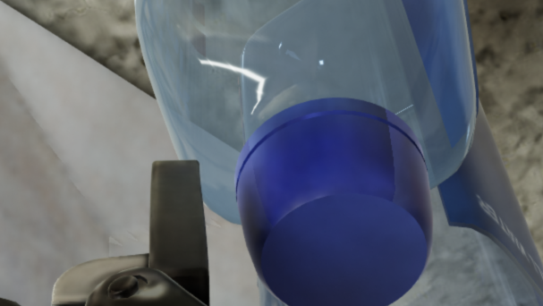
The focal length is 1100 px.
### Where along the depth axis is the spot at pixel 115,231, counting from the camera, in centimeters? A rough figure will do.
Close to 32 cm.

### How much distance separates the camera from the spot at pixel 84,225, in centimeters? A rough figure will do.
The spot at pixel 84,225 sits about 31 cm away.

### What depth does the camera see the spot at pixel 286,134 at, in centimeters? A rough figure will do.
About 17 cm.

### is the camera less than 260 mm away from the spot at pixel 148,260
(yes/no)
yes

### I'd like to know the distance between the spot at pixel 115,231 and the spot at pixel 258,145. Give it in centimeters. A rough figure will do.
16 cm or so.

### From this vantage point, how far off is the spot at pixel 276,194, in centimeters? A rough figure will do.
About 16 cm from the camera.

